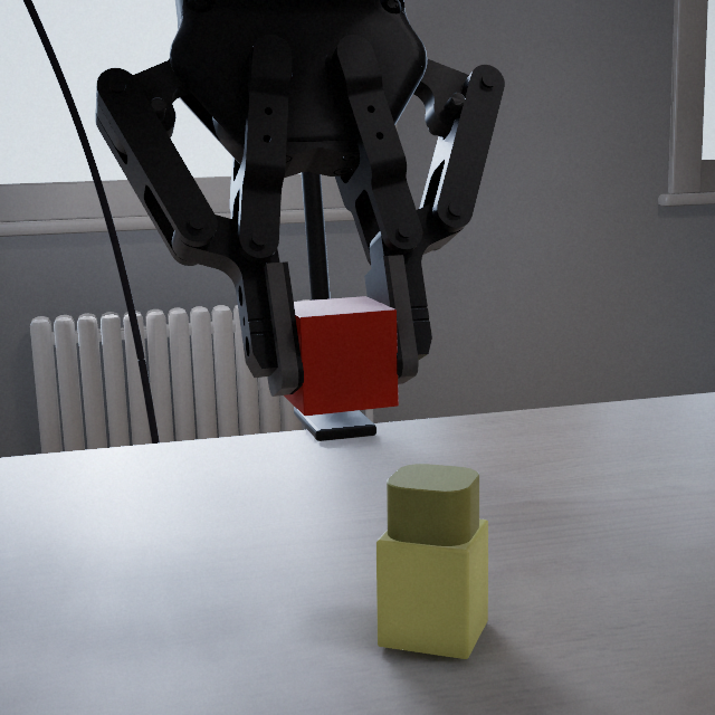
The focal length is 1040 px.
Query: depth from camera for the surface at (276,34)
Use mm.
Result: 326
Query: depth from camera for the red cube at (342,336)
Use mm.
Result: 308
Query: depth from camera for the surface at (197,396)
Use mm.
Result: 1993
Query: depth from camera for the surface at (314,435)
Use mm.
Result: 587
